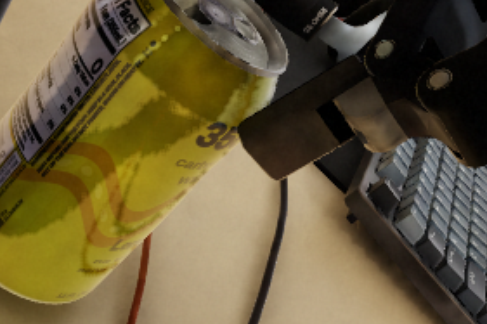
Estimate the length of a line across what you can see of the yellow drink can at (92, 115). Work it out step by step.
True span ~ 6.2 cm
Edge pixels: (37, 72), (190, 191)
Span in pixels = sqrt((190 - 37)**2 + (191 - 72)**2) = 194 px
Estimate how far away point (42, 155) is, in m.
0.24
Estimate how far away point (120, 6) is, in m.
0.23
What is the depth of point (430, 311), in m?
0.50
